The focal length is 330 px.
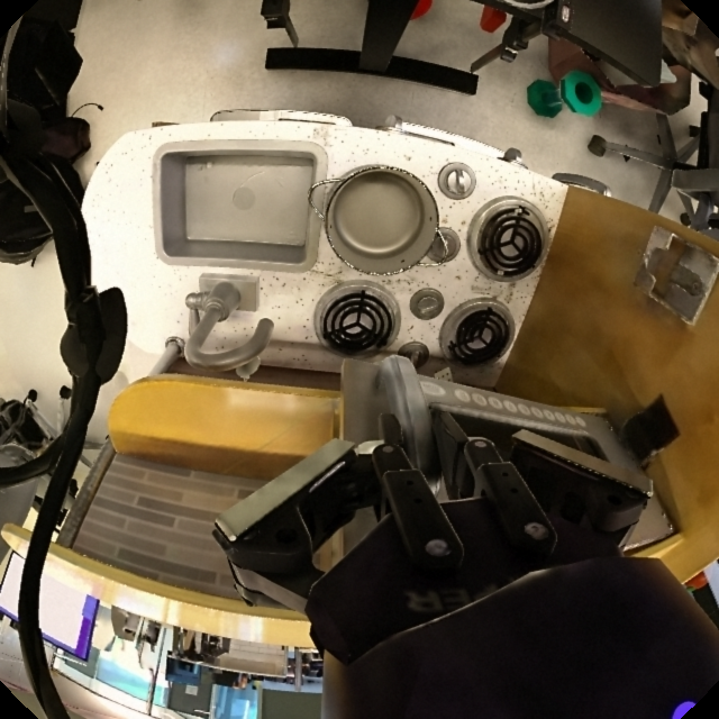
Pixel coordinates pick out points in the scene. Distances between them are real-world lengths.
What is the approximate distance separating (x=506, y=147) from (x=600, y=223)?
691mm

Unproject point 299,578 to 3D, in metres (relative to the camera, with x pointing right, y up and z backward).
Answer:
(-0.015, -0.054, -0.069)

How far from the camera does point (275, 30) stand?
58.7cm

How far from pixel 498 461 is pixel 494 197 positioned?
1.375ft

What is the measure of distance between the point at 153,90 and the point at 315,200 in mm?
881

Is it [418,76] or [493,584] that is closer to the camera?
[493,584]

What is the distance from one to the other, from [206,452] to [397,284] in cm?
34.1

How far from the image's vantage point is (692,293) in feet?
0.641

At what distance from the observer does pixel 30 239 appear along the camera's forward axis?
65.4 centimetres

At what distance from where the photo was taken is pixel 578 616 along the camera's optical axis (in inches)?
1.00

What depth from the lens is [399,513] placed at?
7.9cm

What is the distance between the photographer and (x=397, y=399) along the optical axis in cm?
17.9

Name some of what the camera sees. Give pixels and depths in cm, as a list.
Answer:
- sink basin (237, 203): 45.6 cm
- silver pot (362, 223): 40.5 cm
- green stand (542, 91): 66.5 cm
- tap spout (260, 333): 34.3 cm

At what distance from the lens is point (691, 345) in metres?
0.199

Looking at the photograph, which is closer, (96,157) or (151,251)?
(151,251)

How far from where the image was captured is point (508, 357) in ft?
1.829

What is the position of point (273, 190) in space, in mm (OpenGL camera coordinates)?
(-131, 257, -449)

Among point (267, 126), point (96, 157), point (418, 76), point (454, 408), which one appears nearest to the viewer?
point (454, 408)
